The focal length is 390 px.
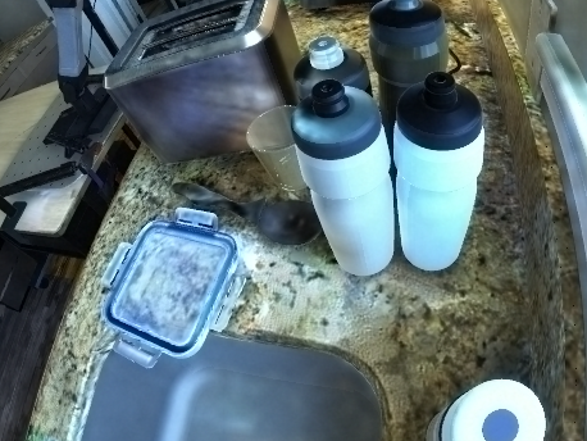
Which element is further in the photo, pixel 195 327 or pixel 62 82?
pixel 62 82

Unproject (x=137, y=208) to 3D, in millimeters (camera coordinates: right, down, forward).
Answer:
(-252, -21, 591)

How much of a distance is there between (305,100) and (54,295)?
6.666 ft

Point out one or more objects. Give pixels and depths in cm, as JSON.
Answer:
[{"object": "white water bottle", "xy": [351, 227], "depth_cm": 33.7}, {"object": "cylindrical container", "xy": [509, 418], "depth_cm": 16.9}, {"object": "silver bread toaster", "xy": [192, 95], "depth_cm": 47.8}, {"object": "clear lid", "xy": [168, 318], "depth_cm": 46.0}, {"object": "spoon", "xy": [294, 223], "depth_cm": 48.7}]

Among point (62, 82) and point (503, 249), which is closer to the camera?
point (503, 249)

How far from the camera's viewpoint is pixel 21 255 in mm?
1774

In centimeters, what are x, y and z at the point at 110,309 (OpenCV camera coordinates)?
(-25.4, 12.2, 48.5)

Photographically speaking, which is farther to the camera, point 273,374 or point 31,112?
point 31,112

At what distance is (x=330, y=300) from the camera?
0.42m

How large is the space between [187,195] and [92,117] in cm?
57.3

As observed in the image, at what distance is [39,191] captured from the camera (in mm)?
869

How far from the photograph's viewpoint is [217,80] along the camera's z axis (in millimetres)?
455

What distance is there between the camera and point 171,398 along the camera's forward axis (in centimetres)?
63.0

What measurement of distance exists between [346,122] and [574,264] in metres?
0.23

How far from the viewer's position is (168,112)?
1.652 feet

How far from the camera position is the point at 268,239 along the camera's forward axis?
0.49m

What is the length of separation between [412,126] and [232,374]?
554mm

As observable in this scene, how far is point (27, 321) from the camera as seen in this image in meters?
1.73
